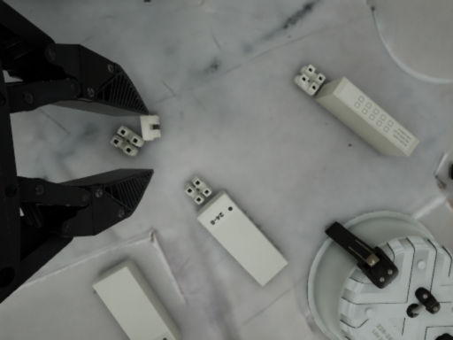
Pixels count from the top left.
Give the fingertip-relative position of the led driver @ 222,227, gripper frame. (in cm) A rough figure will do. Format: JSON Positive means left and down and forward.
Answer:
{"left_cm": -6, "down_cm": 8, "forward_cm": 5}
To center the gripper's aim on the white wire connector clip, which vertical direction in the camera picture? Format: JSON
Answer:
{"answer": "up"}
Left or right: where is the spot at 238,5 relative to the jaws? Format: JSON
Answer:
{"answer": "right"}
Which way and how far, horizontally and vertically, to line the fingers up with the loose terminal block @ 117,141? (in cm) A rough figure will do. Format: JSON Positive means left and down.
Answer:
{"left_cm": 3, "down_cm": 0}
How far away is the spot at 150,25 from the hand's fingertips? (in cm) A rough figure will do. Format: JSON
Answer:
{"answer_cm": 11}
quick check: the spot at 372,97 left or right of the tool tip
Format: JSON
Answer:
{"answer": "right"}
